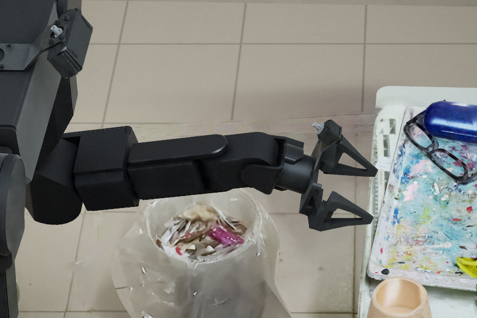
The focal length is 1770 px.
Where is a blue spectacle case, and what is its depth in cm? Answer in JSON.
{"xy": [446, 115], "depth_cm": 277.8}
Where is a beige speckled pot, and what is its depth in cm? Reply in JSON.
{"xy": [396, 300], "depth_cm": 253.0}
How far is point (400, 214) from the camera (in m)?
2.69
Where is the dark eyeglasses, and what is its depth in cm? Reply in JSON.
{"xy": [465, 175], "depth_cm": 272.8}
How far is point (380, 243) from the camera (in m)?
2.63
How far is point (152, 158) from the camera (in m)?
2.57
